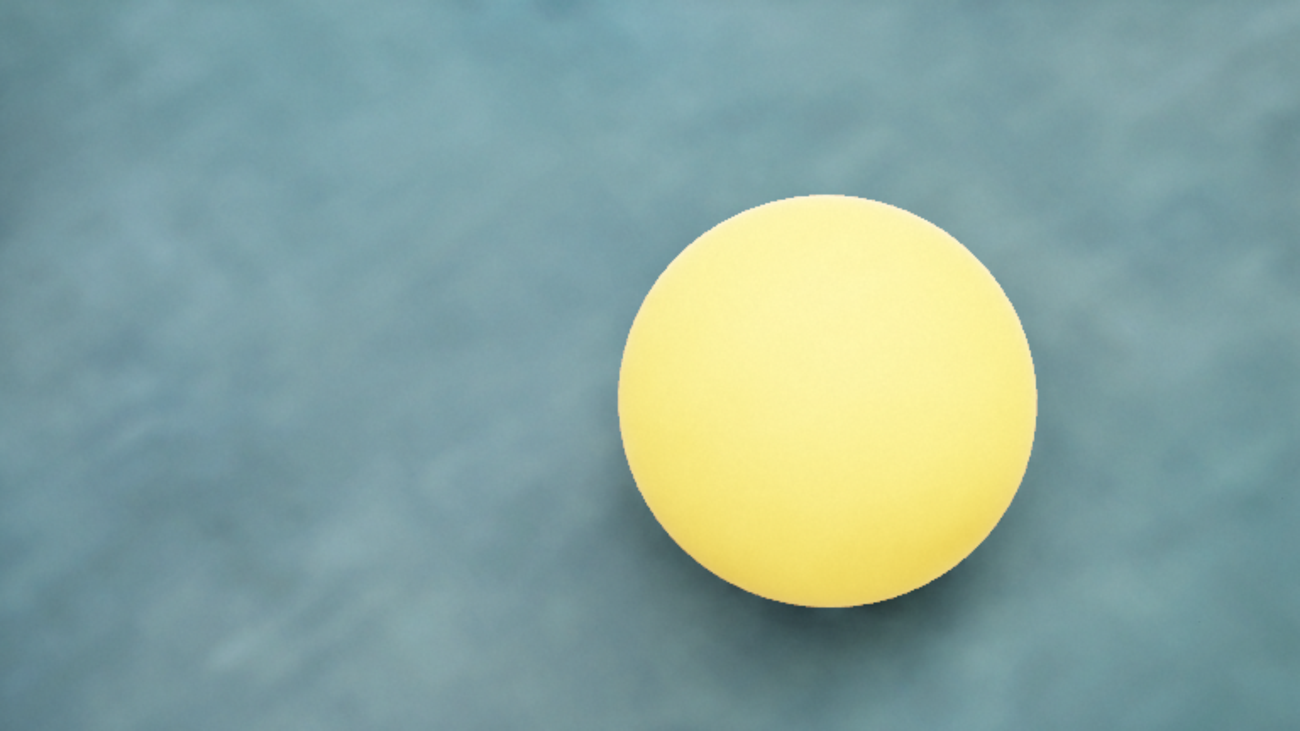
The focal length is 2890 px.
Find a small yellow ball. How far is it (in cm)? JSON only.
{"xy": [774, 357], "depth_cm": 32.2}
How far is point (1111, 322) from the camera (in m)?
0.379
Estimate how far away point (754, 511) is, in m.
0.326
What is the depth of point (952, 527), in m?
0.331
